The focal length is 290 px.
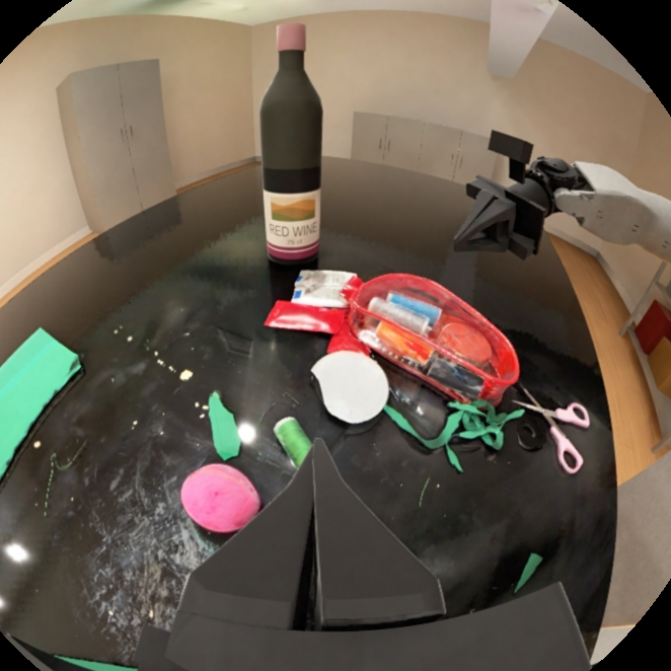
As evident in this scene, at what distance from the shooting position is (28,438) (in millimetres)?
151

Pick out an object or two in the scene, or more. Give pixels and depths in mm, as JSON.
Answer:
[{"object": "white round disc", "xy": [341, 392], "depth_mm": 221}, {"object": "dark wine bottle", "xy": [284, 166], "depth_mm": 270}, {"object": "large green fabric offcut", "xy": [2, 432], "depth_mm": 138}, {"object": "pink handled scissors", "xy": [556, 436], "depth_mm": 199}, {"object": "pink ball", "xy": [225, 493], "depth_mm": 134}, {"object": "tangled green fabric strip", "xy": [469, 412], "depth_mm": 217}]

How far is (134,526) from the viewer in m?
0.132

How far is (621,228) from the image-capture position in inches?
10.13

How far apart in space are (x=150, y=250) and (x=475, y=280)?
19.60 inches

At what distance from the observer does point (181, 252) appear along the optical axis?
38.4 centimetres

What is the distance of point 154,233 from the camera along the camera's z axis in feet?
1.447

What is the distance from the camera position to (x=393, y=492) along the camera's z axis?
173 mm

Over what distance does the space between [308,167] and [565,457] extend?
0.379 metres

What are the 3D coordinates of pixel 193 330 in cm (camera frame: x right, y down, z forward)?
(-14.2, -0.5, 26.8)

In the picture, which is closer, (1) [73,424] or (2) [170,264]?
(1) [73,424]

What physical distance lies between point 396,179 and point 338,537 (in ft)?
2.905

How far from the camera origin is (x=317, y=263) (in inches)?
14.59

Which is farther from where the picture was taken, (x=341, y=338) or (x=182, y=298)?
(x=182, y=298)

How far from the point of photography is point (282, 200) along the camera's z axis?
0.975 feet

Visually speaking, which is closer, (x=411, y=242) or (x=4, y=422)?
(x=4, y=422)

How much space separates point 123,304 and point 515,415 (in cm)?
44.2

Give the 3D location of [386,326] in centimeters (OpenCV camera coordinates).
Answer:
(4.3, -0.7, 24.3)
